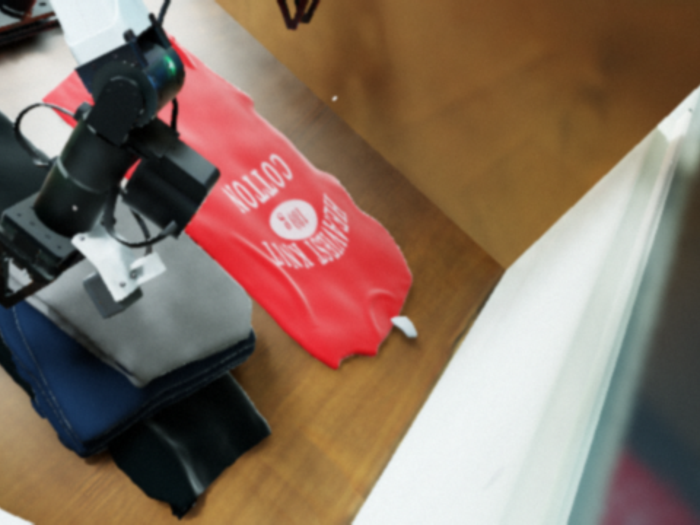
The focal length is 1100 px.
Comparing how far the folded dark blue clothes at [89, 391] and the point at [225, 171] are from the camera, the farther is the point at [225, 171].
The camera depth at the point at [614, 393] is 3 ft.
The picture puts the point at [394, 263] at a depth of 6 ft.
